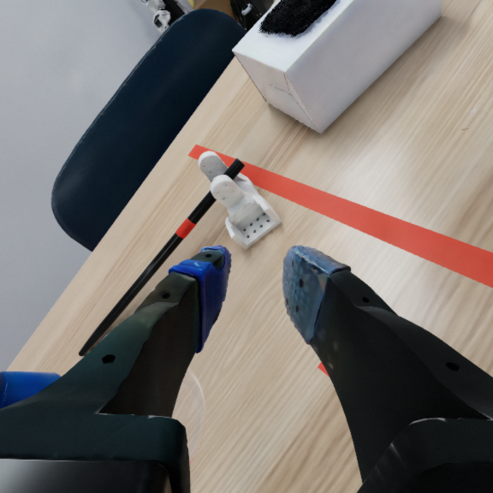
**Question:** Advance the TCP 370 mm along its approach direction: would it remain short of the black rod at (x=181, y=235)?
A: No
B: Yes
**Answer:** A

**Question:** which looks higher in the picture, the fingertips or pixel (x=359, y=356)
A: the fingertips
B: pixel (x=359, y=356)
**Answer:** A

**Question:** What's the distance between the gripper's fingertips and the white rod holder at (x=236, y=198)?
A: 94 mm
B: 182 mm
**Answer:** B

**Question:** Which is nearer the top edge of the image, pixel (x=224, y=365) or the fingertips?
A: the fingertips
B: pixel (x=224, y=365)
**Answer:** A

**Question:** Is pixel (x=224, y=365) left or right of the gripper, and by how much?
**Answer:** 16 mm left.

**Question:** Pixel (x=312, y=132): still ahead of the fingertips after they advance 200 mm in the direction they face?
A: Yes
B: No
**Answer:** A

